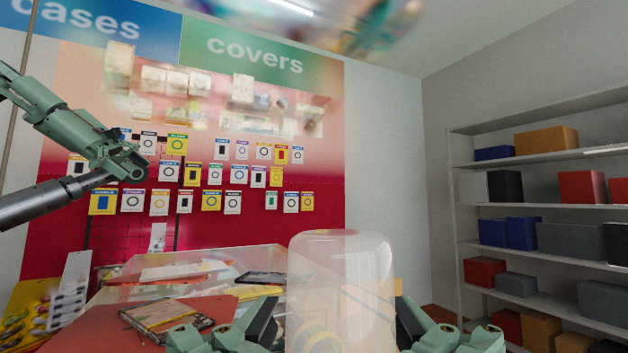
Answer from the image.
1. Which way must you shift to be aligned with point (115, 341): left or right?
From what I can see, left.
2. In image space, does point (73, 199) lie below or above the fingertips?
Point (73, 199) appears above the fingertips in the picture.
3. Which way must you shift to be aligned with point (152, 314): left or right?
From what I can see, left.
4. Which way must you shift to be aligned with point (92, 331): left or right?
From what I can see, left.
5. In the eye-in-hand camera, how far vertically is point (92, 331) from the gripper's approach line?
Target offset 0.102 meters down.
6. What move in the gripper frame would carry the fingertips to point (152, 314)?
The gripper should go 0.266 meters left, 0.096 meters down and 0.217 meters forward.
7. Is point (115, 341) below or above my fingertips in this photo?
Point (115, 341) appears below the fingertips in the photo.
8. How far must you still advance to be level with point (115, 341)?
Point (115, 341): 0.157 meters.
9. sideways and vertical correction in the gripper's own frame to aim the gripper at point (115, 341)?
Shift 0.271 meters left and 0.102 meters down.
